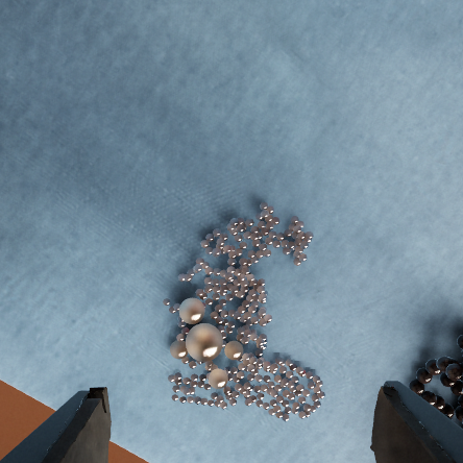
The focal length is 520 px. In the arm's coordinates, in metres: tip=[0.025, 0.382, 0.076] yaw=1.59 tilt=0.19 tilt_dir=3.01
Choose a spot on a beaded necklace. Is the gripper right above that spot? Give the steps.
Beaded necklace: at (201, 343)
Where the gripper would land: (234, 348)
Error right in the image ~ -0.007 m
Error up in the image ~ 0.003 m
Image right, in the arm's axes = (cos(yaw), sin(yaw)) = (cos(1.59), sin(1.59)) = (-0.019, 1.000)
Image up, in the arm's axes = (-sin(yaw), cos(yaw)) = (-1.000, -0.019)
Move = error right * image right + error up * image up = -0.007 * (-0.019, 1.000) + 0.003 * (-1.000, -0.019) = (-0.003, -0.007) m
Goal = tip + move = (0.025, 0.382) + (-0.003, -0.007) = (0.022, 0.375) m
Length of the move = sqrt((-0.003)**2 + (-0.007)**2) = 0.008 m
Lined up (within 0.02 m)? 0.008 < 0.02, so yes
